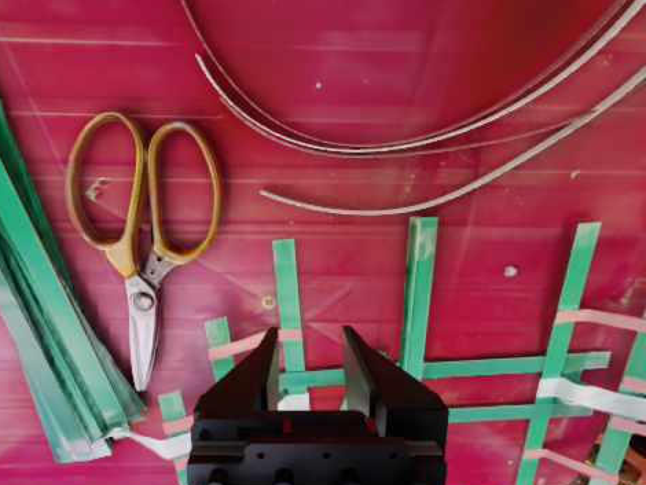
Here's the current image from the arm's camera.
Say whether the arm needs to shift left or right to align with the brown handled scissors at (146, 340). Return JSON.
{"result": "left"}
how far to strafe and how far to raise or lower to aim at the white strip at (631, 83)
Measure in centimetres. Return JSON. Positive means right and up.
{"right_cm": 19.5, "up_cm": 15.3}
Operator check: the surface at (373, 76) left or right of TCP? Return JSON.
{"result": "right"}
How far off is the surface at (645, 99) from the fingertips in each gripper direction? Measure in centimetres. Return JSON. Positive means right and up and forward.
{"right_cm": 21.1, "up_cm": 14.5, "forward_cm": 4.7}
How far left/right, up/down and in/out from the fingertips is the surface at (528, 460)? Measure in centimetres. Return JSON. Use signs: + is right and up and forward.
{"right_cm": 21.9, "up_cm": -17.0, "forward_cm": 10.3}
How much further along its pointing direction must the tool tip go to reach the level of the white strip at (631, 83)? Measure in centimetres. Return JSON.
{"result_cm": 4.0}
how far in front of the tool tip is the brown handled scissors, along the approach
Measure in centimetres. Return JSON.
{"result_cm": 6.7}
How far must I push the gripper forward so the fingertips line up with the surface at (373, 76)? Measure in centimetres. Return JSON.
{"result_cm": 4.7}
